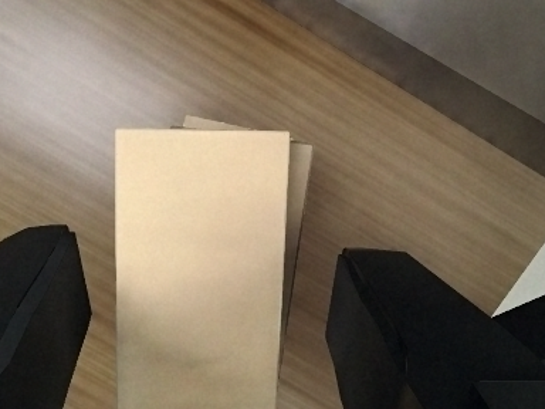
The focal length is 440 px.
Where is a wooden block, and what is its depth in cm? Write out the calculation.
Location: (227, 306)
Edge pixels: (115, 268), (283, 268)
Size in the image = 283 - 115 = 168 px
Actual size ≈ 3.0 cm
Depth = focal length * actual size / size in the image = 440 * 3.0 / 168 = 7.9 cm
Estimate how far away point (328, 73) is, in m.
0.129
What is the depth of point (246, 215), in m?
0.076
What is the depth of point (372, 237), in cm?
13.6
